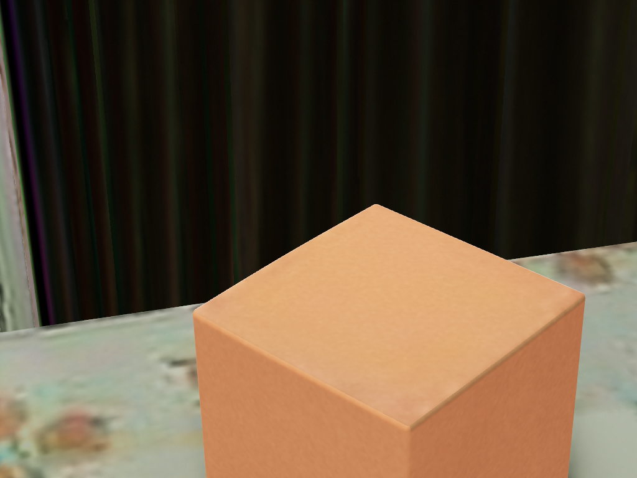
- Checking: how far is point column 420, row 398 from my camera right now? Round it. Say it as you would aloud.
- Thirty-two centimetres.
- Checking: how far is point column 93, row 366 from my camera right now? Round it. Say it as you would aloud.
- Forty-four centimetres.
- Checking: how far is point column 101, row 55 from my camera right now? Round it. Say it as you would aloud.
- Eighty-nine centimetres.
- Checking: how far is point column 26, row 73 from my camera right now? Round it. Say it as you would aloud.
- Ninety-one centimetres.
